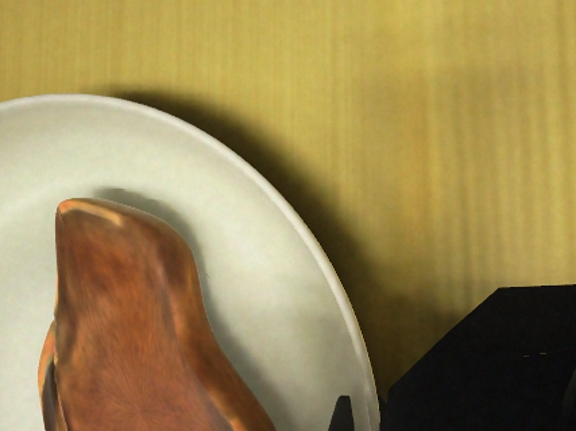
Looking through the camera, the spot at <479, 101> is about 13.9 cm away.
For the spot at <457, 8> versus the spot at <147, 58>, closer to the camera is the spot at <457, 8>.
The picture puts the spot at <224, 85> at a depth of 16.6 cm.
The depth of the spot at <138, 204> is 16.8 cm.
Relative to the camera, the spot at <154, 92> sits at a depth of 17.4 cm.
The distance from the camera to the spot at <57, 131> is 16.2 cm.
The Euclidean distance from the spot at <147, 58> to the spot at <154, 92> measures 1.4 cm.
